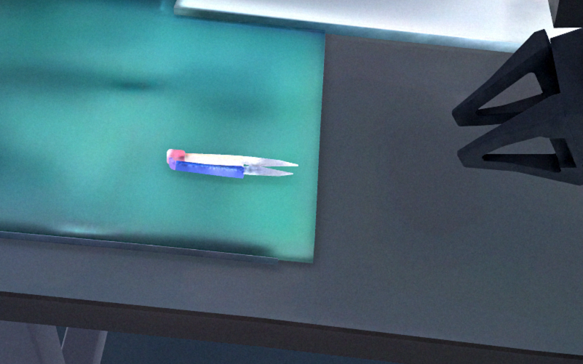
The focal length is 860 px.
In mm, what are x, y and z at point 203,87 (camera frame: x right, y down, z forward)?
(-80, -86, 781)

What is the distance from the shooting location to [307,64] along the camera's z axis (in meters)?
0.812

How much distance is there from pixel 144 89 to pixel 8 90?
0.117 m

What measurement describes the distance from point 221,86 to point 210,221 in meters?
0.154

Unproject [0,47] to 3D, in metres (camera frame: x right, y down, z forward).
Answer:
(-0.266, -0.123, 0.791)

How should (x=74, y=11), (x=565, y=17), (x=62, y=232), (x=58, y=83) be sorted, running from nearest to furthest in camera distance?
(x=565, y=17) < (x=62, y=232) < (x=58, y=83) < (x=74, y=11)

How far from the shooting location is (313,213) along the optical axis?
2.291ft

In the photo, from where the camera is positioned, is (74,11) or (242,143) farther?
(74,11)

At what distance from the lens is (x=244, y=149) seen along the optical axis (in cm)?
73.7

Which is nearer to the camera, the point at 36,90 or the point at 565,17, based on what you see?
the point at 565,17

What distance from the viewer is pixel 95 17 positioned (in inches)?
32.63

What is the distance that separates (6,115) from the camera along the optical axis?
0.738 m

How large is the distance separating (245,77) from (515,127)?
0.339 m

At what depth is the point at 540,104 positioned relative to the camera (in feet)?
1.654

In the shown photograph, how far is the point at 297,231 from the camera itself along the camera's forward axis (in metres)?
0.686

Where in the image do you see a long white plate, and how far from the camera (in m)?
(390,11), 0.859 m

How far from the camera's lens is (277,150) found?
740 mm

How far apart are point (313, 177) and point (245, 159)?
5.9 centimetres
